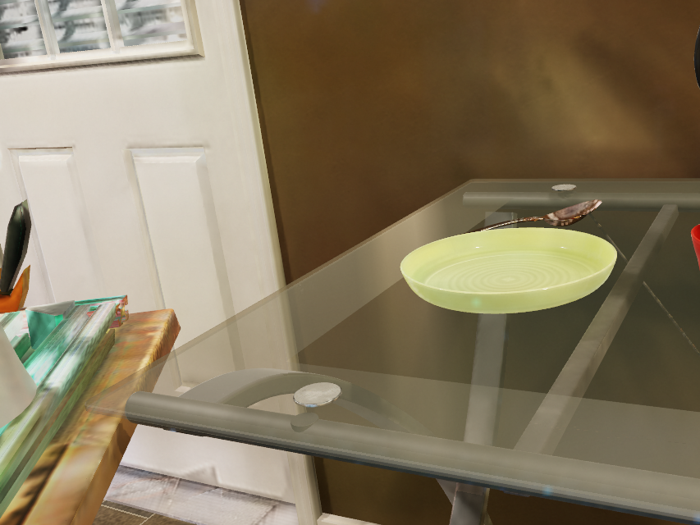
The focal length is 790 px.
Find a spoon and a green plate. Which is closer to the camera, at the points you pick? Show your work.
Spoon: at (566, 219), depth ~ 86.7 cm
Green plate: at (500, 268), depth ~ 72.7 cm
Depths: 72.7 < 86.7
Closer: green plate
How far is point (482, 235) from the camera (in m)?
0.778
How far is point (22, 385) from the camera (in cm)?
52.6
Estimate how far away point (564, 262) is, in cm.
72.5
